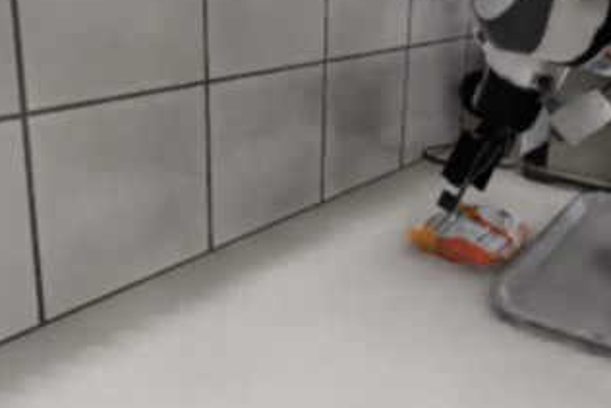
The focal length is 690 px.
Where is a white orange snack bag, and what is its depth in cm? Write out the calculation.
Pixel: (468, 233)
Edges: (419, 226), (523, 243)
Size in pixels = √((523 - 419)² + (243 - 226)²) = 105 px
True size ≈ 12.8 cm
Distance = focal length · true size / size in pixels = 690 · 12.8 / 105 = 84.1 cm
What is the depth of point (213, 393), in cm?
56.0
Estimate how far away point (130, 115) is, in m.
0.681
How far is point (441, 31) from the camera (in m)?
1.165
